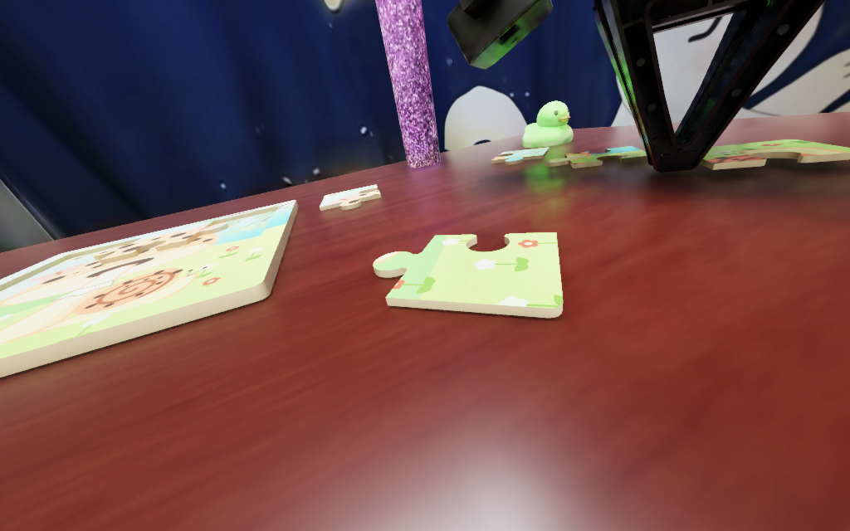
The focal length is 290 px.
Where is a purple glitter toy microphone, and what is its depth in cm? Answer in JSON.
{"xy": [422, 145], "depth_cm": 27.7}
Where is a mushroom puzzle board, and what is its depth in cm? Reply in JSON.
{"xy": [96, 314], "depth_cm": 9.3}
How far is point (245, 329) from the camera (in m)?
0.076
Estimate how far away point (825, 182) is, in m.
0.097
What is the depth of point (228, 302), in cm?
8.5
